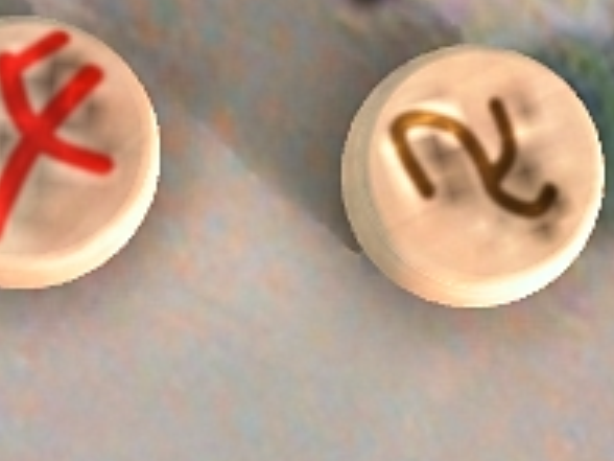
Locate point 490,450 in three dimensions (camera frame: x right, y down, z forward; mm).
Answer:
(17, 20, 223)

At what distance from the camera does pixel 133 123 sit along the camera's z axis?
8.43 inches

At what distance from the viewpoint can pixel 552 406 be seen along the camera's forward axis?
0.224m

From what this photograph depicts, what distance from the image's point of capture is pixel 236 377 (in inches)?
8.70

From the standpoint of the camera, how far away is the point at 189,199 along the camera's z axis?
224mm

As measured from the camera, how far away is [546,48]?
0.761 feet

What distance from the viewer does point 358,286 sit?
224 mm

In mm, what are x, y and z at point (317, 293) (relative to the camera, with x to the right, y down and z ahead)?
(1, 6, 224)

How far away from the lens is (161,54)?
22.7 cm

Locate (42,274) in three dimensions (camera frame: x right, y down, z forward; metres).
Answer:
(-0.023, 0.004, 0.212)

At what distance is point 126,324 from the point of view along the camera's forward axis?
221mm

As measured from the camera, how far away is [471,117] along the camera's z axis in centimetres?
21.8
